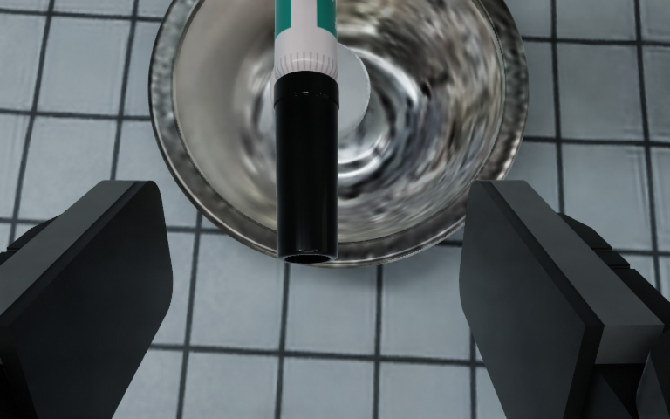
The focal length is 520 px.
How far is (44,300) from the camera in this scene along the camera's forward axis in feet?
0.158

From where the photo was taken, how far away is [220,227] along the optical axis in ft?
0.568

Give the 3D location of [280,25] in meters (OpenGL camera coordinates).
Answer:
(-0.014, 0.046, -0.129)

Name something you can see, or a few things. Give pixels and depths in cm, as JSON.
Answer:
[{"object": "black marker cap", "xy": [316, 211], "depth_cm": 11.4}]

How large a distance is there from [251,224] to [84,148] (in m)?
0.100

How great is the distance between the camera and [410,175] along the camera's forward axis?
0.711 feet

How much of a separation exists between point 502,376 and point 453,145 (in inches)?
6.08

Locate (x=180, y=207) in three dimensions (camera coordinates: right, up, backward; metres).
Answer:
(-0.066, 0.001, -0.220)

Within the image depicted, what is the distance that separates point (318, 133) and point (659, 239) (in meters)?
0.174

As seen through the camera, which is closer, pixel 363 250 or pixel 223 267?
pixel 363 250

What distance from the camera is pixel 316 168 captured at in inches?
4.59

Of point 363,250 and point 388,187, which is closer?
point 363,250

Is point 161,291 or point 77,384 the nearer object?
point 77,384

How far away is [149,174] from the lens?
0.222m

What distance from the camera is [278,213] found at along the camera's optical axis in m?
0.118

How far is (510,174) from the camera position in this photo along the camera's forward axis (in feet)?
0.731

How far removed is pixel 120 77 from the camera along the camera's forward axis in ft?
0.755
